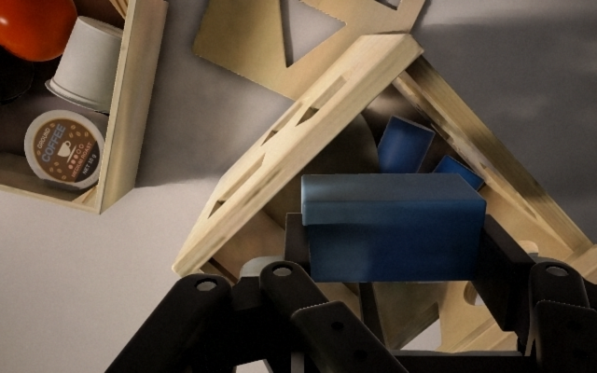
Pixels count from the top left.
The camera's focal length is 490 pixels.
Of the spot at pixel 192,51 and the blue block @ 438,243, the camera is closer to the blue block @ 438,243.
The z-distance from the camera to the spot at pixel 449,188 is 16.1 centimeters.
The Euclidean distance from the blue block @ 438,243 to the spot at pixel 562,20 measures 24.4 centimeters.
Of the spot at pixel 472,23 and the spot at pixel 357,197, the more distant from the viewpoint is the spot at pixel 472,23.
When the spot at pixel 562,20 and the spot at pixel 118,85 are compared by camera distance, the farther is the spot at pixel 562,20.
A string stretched from the spot at pixel 593,211 to the spot at pixel 449,188 would measure 25.4 centimeters.
